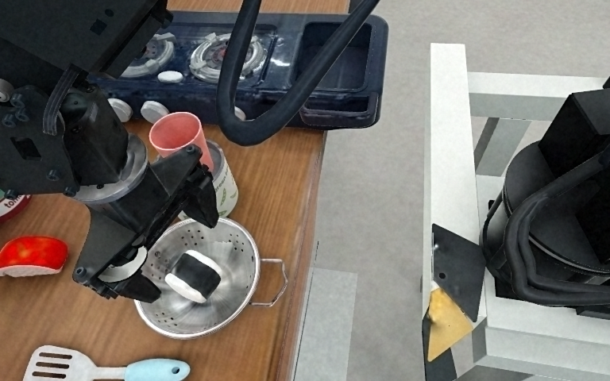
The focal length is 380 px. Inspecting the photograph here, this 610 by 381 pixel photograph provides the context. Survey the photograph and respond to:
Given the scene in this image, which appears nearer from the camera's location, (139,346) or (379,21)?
(139,346)

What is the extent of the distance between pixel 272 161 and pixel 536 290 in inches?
10.42

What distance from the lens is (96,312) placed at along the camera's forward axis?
324mm

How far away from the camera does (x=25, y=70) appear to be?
0.380ft

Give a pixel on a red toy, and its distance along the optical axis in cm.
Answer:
(49, 259), 33.2 cm

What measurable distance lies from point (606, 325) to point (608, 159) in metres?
0.146

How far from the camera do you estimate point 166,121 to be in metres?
0.315

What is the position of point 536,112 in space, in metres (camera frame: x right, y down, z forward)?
(0.291, -0.098, 0.481)

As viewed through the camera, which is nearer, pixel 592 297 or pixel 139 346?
pixel 592 297

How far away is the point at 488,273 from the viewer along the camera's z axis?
302 millimetres

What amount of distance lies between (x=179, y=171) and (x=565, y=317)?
0.289 meters

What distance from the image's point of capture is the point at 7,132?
131mm

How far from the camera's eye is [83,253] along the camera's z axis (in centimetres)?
20.5

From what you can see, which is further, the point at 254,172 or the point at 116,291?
the point at 254,172

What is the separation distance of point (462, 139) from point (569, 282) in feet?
0.661

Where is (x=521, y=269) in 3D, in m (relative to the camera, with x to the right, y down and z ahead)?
(0.119, 0.044, 0.211)

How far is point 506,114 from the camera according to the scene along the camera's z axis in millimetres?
493

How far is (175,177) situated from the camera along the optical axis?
229mm
